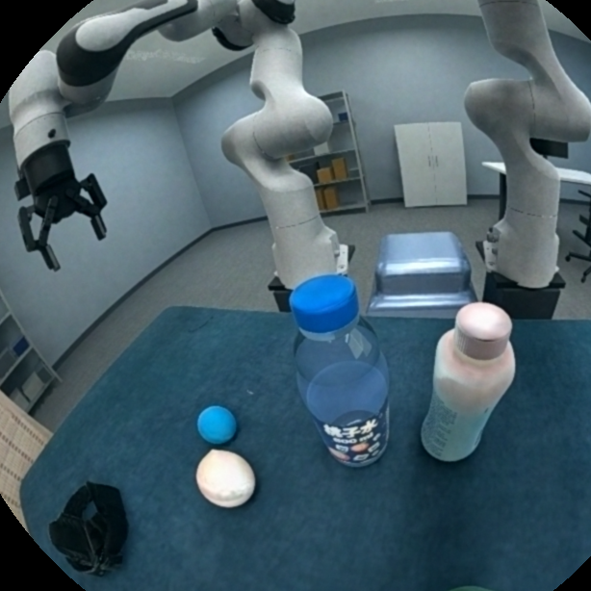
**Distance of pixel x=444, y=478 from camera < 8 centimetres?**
no

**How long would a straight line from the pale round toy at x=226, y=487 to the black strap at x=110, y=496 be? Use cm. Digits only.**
20.8

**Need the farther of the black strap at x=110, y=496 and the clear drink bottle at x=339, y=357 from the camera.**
black strap

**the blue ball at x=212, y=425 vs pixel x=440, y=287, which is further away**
pixel x=440, y=287

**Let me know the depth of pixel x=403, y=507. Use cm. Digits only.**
17.3

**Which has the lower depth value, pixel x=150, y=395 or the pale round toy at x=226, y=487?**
pale round toy at x=226, y=487

